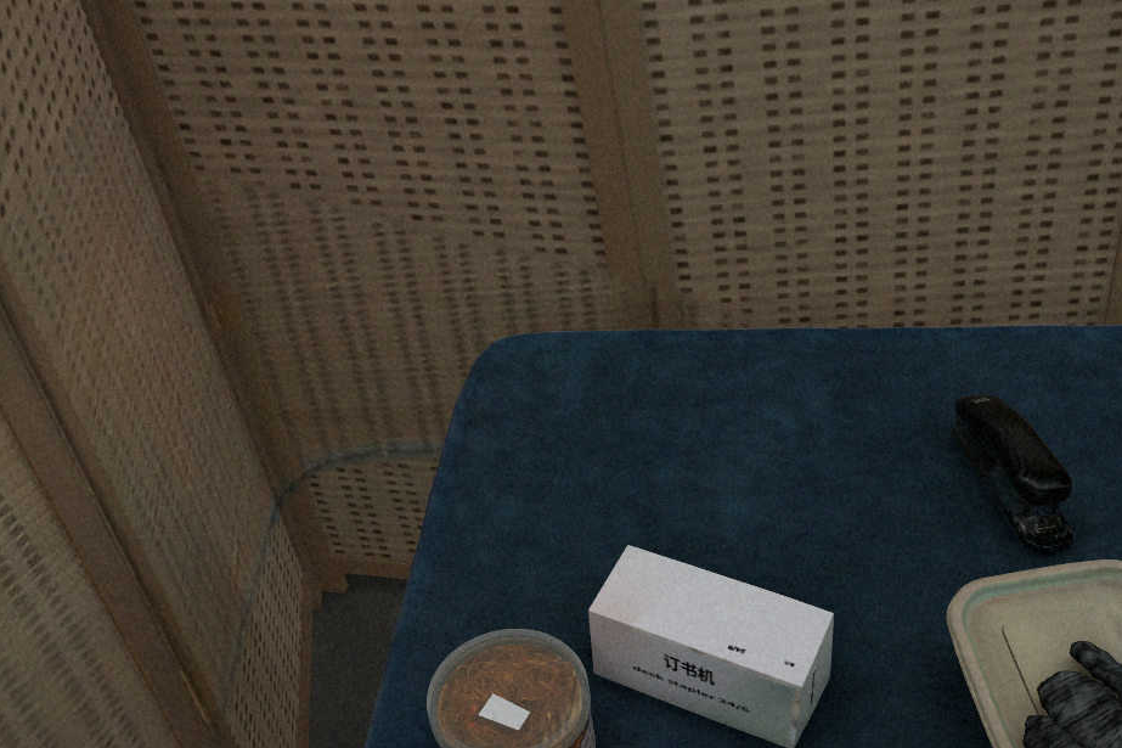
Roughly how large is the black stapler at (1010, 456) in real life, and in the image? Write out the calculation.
Real size ≈ 12.1 cm
Endpoints: (971, 395), (1069, 547)
Apparent size = √((1069 - 971)² + (547 - 395)²) = 181 px
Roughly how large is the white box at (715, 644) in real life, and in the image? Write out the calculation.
Real size ≈ 13.7 cm
Endpoints: (595, 599), (825, 686)
Apparent size = √((825 - 595)² + (686 - 599)²) = 246 px
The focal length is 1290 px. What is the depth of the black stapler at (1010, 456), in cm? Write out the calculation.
Distance from the camera = focal length · real size / apparent size = 1290 · 12.1 / 181 = 86.2 cm
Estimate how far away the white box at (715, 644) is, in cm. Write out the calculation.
Distance from the camera = focal length · real size / apparent size = 1290 · 13.7 / 246 = 71.8 cm
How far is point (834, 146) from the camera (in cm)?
124.1
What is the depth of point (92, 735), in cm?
108.5
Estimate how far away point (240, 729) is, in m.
1.325
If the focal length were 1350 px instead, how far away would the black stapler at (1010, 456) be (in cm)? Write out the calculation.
Distance from the camera = focal length · real size / apparent size = 1350 · 12.1 / 181 = 90.2 cm
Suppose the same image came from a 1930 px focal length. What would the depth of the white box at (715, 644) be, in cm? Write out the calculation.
Distance from the camera = focal length · real size / apparent size = 1930 · 13.7 / 246 = 107.5 cm
